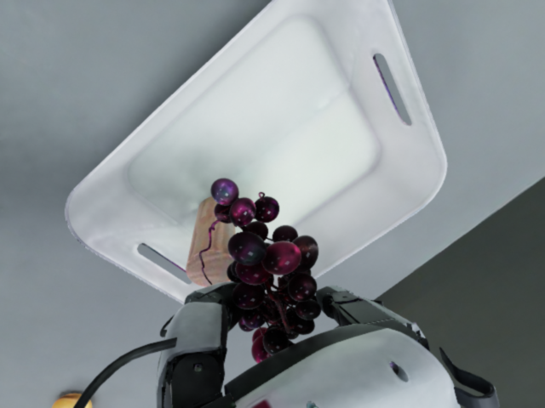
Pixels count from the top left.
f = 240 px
From this vantage point, how far off is the surface at (364, 246) in millimeters? 254 mm
depth of the surface at (358, 29)
[millimeters] 189 mm
Depth comparison between the surface at (27, 270) and the surface at (288, 257): which is farther? the surface at (27, 270)
100 mm: is the surface at (318, 59) farther than that from the camera? yep
